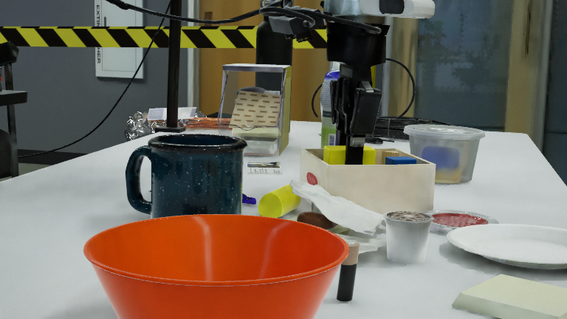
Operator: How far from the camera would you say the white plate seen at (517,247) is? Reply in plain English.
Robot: The photo places the white plate seen at (517,247) at a depth of 0.805 m.
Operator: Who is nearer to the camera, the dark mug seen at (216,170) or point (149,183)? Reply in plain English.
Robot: Looking at the dark mug seen at (216,170) and point (149,183), what sits nearer the lens is the dark mug seen at (216,170).
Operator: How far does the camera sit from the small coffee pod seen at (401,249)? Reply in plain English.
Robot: The camera is separated from the small coffee pod seen at (401,249) by 0.737 m.
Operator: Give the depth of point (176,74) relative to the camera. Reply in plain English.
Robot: From the look of it, point (176,74) is 1.631 m from the camera.
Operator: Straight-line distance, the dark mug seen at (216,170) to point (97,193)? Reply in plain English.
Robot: The real-world distance between the dark mug seen at (216,170) and point (97,193) is approximately 0.269 m.
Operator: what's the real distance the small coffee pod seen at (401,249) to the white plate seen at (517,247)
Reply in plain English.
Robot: The real-world distance between the small coffee pod seen at (401,249) and the white plate seen at (517,247) is approximately 0.144 m.
